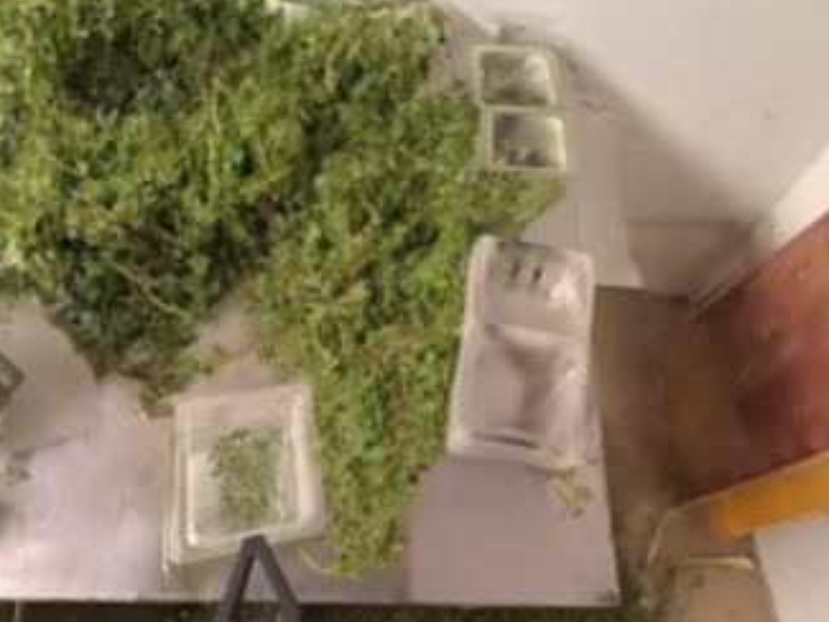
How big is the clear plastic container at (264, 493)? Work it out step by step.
Actual span ≈ 11.3 cm
Edge pixels: (176, 479), (318, 463)
Span in the image = √((318 − 176)² + (479 − 463)²) = 143 px
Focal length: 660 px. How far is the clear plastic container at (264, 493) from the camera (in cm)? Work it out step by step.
Distance from the camera = focal length × actual span ÷ span in the image = 660 × 11.3 ÷ 143 = 52.2 cm
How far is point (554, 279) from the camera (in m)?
0.78
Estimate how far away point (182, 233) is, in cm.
74.0
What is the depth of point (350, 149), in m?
0.84
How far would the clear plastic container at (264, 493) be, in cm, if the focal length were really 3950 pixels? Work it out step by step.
Distance from the camera = focal length × actual span ÷ span in the image = 3950 × 11.3 ÷ 143 = 312.1 cm
